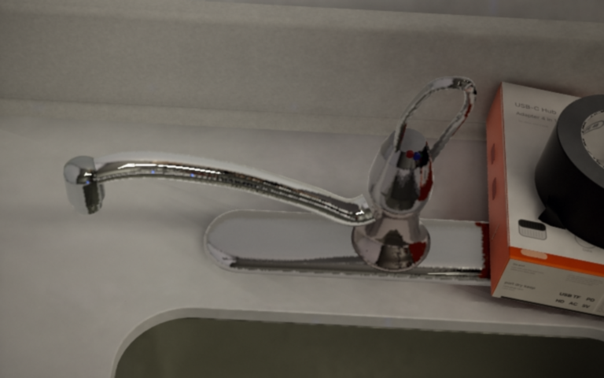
The tap spout at (x=90, y=179) is at a depth of 55 cm.
The spot at (x=334, y=35) is at a depth of 74 cm.
The spot at (x=157, y=369) is at a depth of 71 cm.
The spot at (x=242, y=120) is at a depth of 80 cm.
